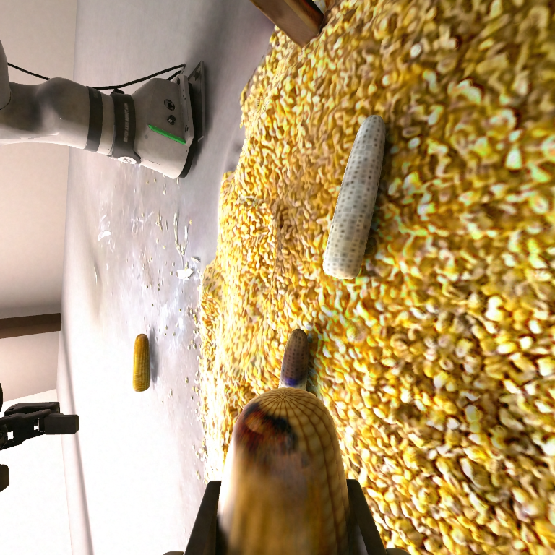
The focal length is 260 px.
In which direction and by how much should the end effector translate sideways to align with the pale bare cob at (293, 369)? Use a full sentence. The sideways correction needed to align the end effector with the pale bare cob at (293, 369) is 0.6 inches to the right.
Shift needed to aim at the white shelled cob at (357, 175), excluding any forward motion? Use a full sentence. You point straight at the white shelled cob at (357, 175) after moving 2.5 inches to the right and 7.0 inches up.
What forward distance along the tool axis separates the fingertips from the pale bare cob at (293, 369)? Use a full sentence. Only counting the approach direction, the pale bare cob at (293, 369) is forward of the fingertip plane by 6.0 inches.
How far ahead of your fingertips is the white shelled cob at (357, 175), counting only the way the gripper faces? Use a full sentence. The approach-axis offset between the TCP and the white shelled cob at (357, 175) is 3.7 inches.
